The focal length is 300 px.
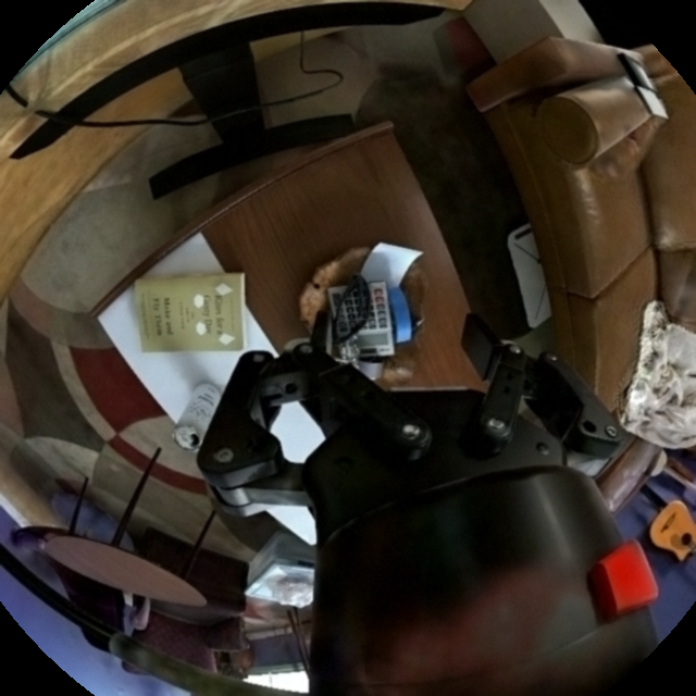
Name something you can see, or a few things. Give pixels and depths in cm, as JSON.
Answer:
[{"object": "plastic bag", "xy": [290, 589], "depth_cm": 107.3}, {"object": "long black cable", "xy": [132, 122], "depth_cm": 22.7}, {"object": "olive-green book", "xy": [161, 323], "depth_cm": 46.4}, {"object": "blue tape roll", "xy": [394, 294], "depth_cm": 48.2}, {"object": "calculator", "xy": [377, 343], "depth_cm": 54.1}]

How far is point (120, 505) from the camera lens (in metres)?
1.089

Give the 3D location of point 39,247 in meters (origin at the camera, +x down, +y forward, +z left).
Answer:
(-0.384, 0.640, 1.177)

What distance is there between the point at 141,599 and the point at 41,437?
3.089ft

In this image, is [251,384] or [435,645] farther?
[251,384]

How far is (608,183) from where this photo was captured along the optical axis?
0.543 metres

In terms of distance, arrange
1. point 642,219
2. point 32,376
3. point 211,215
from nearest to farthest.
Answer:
point 211,215 → point 642,219 → point 32,376

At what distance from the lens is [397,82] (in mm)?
724

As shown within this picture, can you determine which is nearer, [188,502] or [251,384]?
[251,384]

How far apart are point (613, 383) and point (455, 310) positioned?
907 mm

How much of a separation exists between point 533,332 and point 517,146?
0.837 metres

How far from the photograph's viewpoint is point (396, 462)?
7.3 centimetres

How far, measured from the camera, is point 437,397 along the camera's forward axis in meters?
0.095

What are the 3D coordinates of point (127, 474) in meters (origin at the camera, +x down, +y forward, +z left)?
(0.596, 1.036, 1.037)

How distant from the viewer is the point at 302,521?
745mm

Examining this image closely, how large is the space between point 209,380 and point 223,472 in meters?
0.547

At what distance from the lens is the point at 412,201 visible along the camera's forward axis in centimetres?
50.8

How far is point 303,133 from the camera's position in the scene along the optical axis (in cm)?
64.8
